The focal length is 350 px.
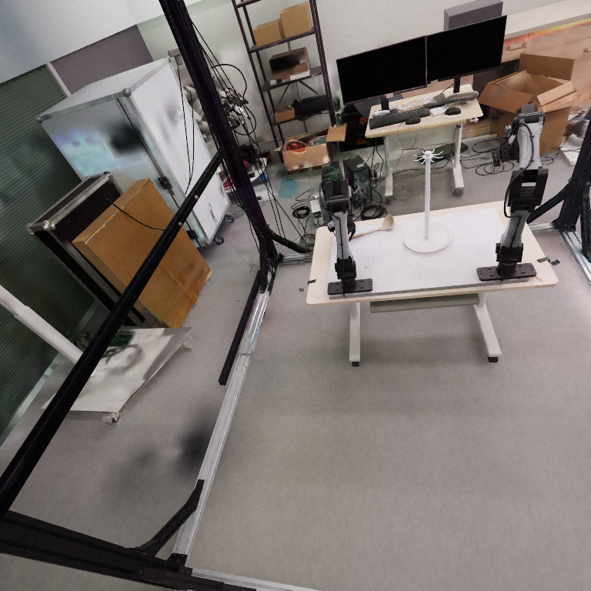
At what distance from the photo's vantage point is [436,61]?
2510 mm

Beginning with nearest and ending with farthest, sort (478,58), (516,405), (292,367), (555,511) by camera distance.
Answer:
(555,511) → (516,405) → (292,367) → (478,58)

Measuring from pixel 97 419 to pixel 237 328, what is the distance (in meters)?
1.06

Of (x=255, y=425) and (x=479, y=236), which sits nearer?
(x=479, y=236)

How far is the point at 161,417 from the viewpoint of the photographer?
2.12 meters

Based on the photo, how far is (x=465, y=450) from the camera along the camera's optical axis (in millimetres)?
1564

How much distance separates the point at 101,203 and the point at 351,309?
189.5 centimetres

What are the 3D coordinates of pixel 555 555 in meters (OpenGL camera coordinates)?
(0.943, -0.941, -1.255)

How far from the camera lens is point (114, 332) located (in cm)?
122.6

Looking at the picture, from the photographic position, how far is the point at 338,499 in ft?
5.12

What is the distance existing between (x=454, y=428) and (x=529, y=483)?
1.099 ft

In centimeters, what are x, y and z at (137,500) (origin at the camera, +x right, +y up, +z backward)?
(-82.0, -106.4, -179.7)

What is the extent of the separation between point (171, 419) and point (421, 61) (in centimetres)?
295.3

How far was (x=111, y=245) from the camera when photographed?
2.18 m

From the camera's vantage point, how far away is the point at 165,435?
2.02 m

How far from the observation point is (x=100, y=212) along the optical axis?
8.008 feet

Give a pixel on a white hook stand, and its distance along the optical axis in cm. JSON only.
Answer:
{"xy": [438, 236], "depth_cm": 162.4}

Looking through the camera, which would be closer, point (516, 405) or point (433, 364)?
point (516, 405)
